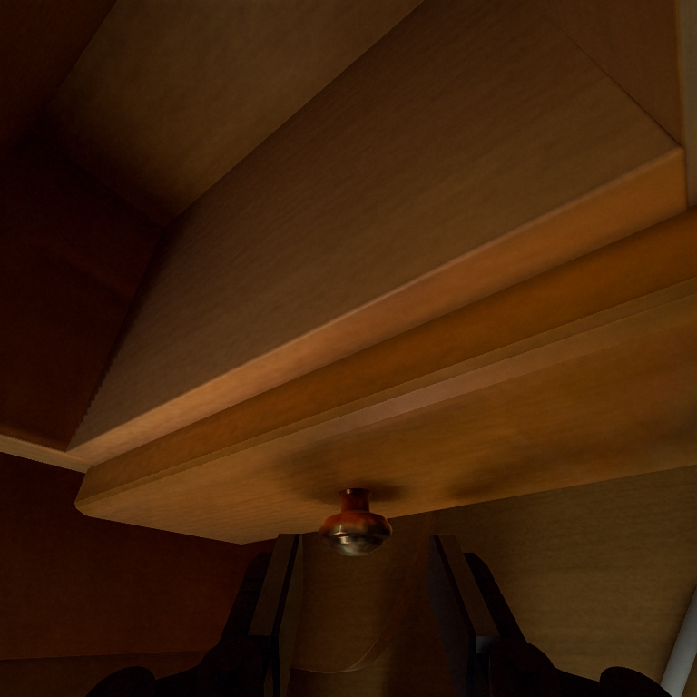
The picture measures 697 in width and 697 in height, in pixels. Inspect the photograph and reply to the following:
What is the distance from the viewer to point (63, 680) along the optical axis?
0.206 m

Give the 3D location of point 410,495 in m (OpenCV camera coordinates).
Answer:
(0.021, 0.049, 0.129)

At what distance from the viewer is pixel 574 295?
0.067 metres

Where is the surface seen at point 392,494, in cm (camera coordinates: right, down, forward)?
(1.4, 4.8, 12.8)

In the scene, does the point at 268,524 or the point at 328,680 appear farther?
the point at 328,680

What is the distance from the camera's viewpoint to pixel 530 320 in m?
0.070

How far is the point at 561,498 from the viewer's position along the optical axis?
0.258 metres

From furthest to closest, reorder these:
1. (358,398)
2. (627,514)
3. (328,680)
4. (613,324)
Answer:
(328,680), (627,514), (358,398), (613,324)

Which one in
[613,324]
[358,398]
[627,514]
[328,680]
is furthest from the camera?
[328,680]

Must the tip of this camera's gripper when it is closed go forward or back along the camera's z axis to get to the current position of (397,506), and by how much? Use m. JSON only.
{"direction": "forward", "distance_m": 0.025}

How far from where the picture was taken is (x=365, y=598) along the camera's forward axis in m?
0.286

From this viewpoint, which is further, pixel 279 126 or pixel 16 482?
pixel 16 482

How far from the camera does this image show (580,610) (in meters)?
0.226

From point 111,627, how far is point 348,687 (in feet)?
0.556

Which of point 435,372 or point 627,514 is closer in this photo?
point 435,372

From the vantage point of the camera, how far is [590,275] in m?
0.067

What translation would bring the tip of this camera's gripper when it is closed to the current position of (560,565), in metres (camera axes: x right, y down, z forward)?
(0.126, 0.068, 0.126)

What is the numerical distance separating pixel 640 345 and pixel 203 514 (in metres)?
0.146

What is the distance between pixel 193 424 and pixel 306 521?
65 millimetres

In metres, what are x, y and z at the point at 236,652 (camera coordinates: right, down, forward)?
(-0.022, 0.059, 0.076)

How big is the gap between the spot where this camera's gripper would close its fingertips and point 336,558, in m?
0.226

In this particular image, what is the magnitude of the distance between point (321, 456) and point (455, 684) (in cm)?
6.2

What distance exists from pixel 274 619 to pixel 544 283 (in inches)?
3.56

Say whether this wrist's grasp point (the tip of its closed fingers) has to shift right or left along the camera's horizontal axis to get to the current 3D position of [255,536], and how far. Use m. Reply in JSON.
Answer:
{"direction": "left", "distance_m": 0.049}

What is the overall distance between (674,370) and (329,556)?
12.23 inches

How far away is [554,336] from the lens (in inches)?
2.62

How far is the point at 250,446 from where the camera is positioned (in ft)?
0.337
